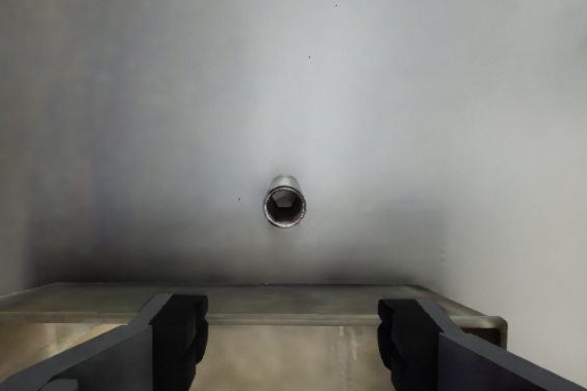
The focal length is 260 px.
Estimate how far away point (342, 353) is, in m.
0.154
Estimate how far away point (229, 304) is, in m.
0.122
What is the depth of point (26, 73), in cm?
15.4
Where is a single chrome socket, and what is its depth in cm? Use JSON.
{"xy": [284, 202], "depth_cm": 13.0}
